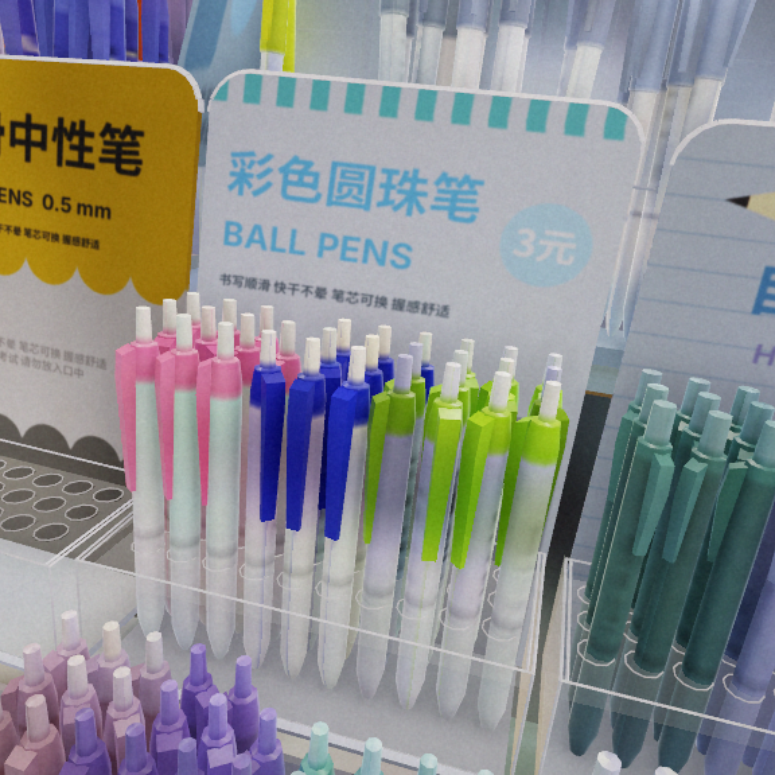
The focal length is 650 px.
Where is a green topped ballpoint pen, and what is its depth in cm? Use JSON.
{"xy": [481, 471], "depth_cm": 20.9}
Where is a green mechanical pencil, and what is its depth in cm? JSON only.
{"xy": [655, 455], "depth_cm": 19.5}
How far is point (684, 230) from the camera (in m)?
0.236
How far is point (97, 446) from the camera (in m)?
0.306
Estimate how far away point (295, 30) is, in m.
0.287
